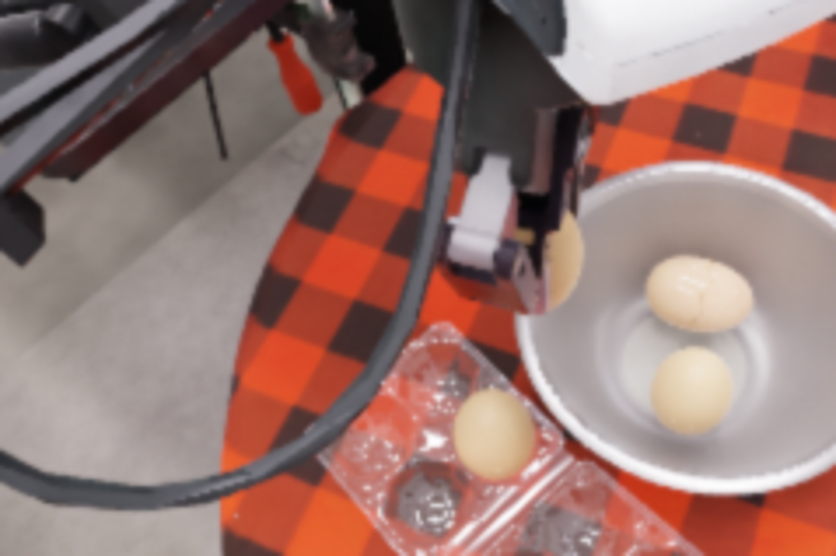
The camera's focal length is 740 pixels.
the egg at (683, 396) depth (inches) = 15
